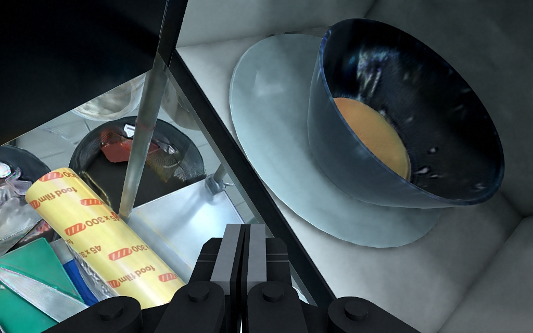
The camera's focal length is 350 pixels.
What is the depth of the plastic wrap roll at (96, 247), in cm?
69.5
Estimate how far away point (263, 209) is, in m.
0.279
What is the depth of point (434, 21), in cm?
39.4
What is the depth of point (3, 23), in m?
0.169
